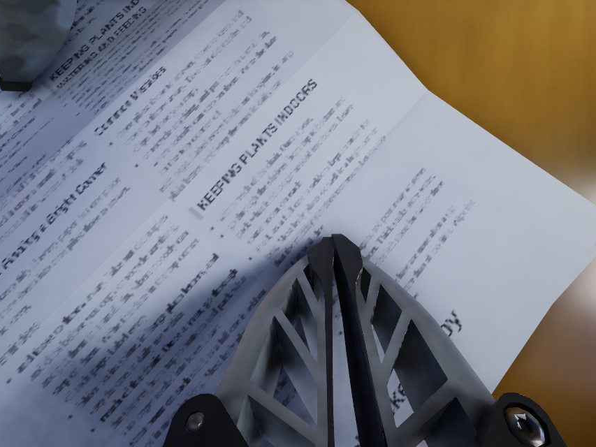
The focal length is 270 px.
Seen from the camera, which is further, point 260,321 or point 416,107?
point 416,107

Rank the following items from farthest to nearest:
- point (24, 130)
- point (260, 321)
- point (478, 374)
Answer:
point (24, 130), point (478, 374), point (260, 321)

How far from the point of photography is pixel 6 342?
0.10 m

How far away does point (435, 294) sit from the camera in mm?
97

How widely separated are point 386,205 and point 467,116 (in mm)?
54

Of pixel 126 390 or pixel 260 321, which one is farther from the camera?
pixel 126 390

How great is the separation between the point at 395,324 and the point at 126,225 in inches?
3.71

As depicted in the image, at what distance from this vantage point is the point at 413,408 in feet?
0.22

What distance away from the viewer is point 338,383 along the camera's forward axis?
9.5 cm

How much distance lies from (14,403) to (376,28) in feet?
0.65

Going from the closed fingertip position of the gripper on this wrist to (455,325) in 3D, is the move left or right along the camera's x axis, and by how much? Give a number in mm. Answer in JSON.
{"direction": "right", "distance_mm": 44}

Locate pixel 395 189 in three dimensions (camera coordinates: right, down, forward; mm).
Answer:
(39, -13, 105)

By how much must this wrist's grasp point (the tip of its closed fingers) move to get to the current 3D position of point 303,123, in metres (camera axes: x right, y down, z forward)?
(-0.011, -0.051, 0.004)

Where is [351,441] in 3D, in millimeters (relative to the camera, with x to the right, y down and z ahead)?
(19, 74, 91)

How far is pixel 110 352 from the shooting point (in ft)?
0.33

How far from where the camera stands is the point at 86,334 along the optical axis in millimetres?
99

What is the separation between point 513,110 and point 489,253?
63 mm

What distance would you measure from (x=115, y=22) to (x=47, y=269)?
11.4 cm

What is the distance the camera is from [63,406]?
0.323 feet

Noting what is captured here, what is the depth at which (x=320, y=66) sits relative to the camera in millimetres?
106

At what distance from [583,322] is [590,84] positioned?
3.90 inches

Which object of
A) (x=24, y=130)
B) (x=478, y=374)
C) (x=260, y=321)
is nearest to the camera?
(x=260, y=321)

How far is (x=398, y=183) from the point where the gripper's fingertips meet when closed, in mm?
39

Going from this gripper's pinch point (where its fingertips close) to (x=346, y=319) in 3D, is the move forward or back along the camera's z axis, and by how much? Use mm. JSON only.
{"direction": "back", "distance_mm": 24}

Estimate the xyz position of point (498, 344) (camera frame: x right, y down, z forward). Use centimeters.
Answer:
(7.1, 4.3, 9.1)

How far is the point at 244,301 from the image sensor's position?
104 millimetres

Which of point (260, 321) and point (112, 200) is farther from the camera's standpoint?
point (112, 200)
